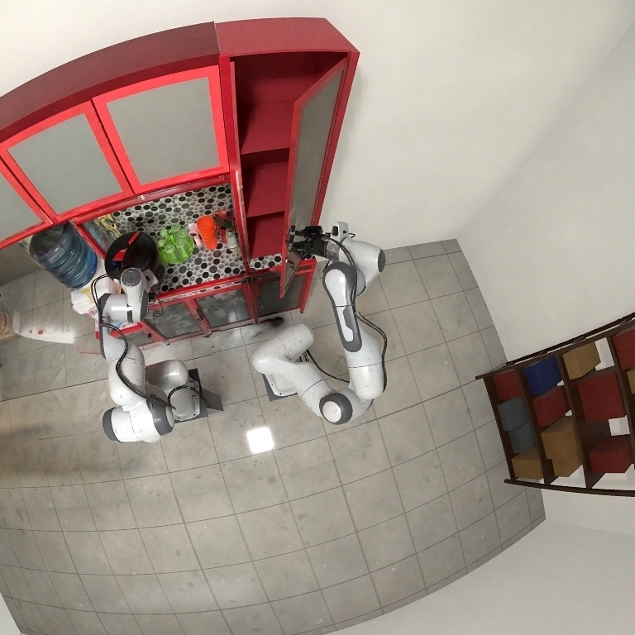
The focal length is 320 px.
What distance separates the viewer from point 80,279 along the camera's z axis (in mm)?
1245

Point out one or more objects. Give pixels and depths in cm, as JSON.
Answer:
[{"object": "orange tumbler", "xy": [211, 238], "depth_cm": 152.2}, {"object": "tall red cabinet door", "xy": [307, 177], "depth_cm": 94.9}]

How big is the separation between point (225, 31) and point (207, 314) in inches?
62.79

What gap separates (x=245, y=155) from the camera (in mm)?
1306

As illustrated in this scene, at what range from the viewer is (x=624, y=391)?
1094 mm

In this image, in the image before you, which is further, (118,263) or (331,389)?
(118,263)

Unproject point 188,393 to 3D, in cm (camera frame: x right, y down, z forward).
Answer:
(-57.1, 33.7, 129.0)

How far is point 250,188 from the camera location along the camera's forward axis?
4.384 feet

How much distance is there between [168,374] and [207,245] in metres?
0.803

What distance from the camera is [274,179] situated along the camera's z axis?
137.0cm

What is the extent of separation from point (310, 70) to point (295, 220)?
61.5 cm

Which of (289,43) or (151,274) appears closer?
(289,43)

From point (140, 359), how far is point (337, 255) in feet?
2.160

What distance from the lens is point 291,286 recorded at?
6.279 ft

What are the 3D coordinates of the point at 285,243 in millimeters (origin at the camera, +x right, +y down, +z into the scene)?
(-111, -258, 1081)

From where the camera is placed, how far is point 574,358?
148.4 centimetres

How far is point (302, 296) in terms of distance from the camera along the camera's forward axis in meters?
2.113

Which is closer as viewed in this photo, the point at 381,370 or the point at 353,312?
the point at 353,312
